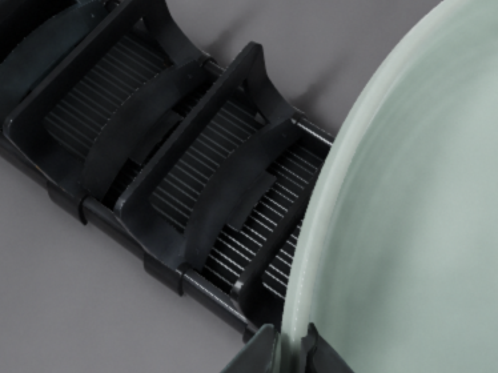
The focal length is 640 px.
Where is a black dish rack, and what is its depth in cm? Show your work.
Pixel: (163, 119)
Endpoints: (58, 206), (185, 36)
Apparent span = √((185 - 58)² + (206 - 36)²) = 212 px
Physical span ≈ 11.4 cm
Distance = focal length × physical span / apparent span = 640 × 11.4 / 212 = 34.4 cm
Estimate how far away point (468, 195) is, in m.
0.167
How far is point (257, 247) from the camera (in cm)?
33.8
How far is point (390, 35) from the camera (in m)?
0.400
